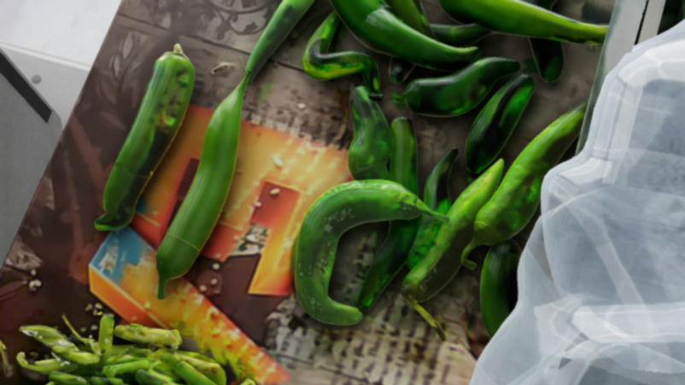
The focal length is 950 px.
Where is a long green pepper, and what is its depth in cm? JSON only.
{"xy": [212, 176], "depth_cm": 61.9}
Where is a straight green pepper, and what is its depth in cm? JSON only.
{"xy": [160, 104], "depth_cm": 62.4}
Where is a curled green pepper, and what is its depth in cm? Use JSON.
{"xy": [360, 201], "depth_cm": 61.1}
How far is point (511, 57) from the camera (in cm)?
67.1
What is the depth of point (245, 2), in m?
0.672
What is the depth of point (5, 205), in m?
1.011
